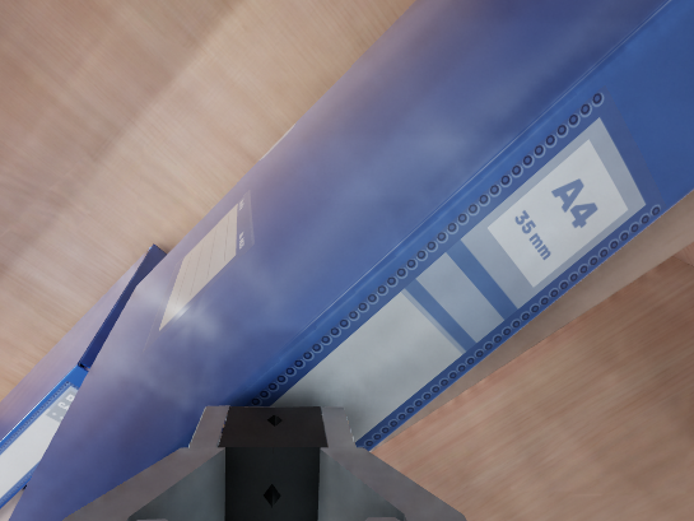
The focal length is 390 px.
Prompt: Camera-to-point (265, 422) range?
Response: Depth: 0.074 m.

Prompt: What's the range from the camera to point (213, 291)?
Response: Maybe 0.138 m.

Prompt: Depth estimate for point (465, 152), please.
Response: Its depth is about 0.084 m.

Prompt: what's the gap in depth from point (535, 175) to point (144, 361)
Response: My estimate is 0.062 m.

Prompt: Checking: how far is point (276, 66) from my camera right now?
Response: I'd estimate 0.397 m.

